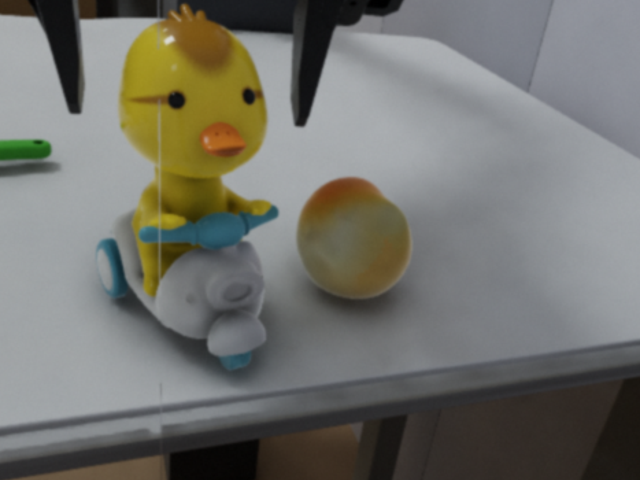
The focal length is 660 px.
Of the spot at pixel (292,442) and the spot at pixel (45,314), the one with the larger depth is the spot at pixel (292,442).
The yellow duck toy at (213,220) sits 240 millimeters from the camera.
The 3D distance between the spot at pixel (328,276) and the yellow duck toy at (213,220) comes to 71 millimeters.
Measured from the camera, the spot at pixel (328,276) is 292 millimeters away.
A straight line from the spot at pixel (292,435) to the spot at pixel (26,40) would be 846 millimeters long.
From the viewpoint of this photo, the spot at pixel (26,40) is 602 millimeters away.
